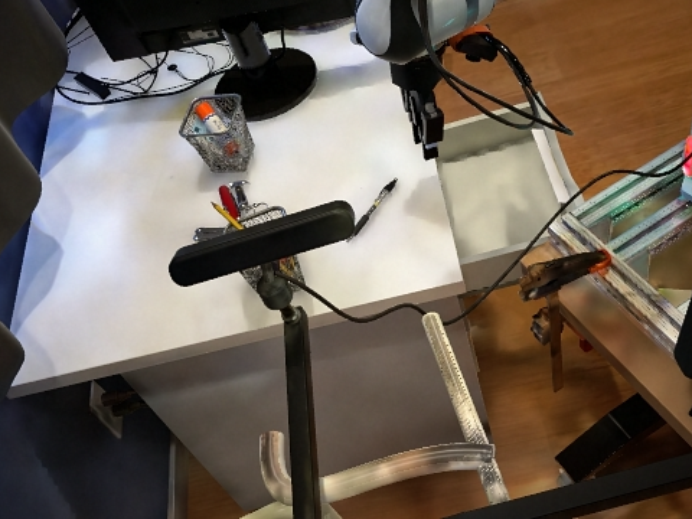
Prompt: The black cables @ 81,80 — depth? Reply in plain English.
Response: Around 1.78 m.

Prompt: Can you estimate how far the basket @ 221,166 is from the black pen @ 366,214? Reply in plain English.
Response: Approximately 0.31 m.

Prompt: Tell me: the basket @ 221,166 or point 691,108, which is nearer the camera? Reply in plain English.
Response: the basket @ 221,166

